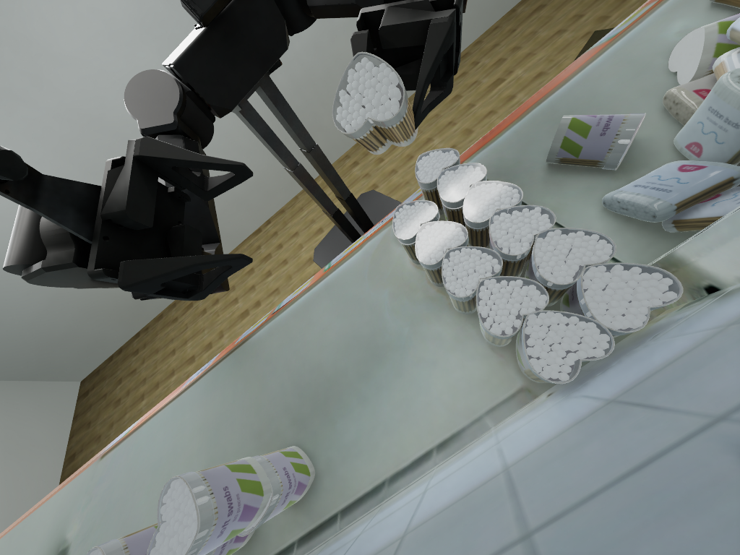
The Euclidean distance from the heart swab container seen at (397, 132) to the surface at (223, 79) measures 55.5 cm.
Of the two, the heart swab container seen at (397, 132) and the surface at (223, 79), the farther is the surface at (223, 79).
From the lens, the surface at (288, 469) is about 27.5 cm away.
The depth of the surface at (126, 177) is 18.4 cm.
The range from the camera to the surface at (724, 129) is 23.0 cm.
